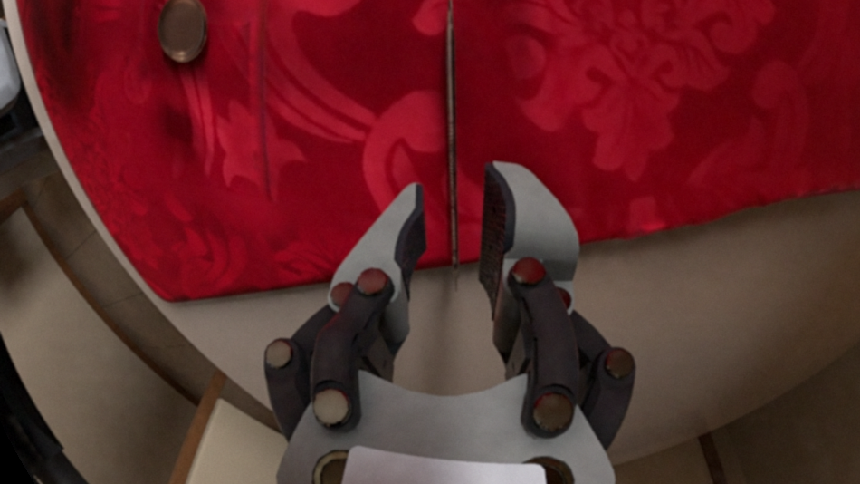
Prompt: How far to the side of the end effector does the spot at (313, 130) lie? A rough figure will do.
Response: Left: 7 centimetres

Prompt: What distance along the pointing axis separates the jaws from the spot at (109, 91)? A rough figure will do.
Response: Around 4 centimetres

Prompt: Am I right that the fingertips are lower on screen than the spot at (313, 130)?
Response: Yes

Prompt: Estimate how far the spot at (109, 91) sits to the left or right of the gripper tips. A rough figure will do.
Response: Left: 21 centimetres

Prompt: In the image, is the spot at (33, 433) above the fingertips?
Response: No

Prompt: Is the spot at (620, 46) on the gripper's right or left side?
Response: Right

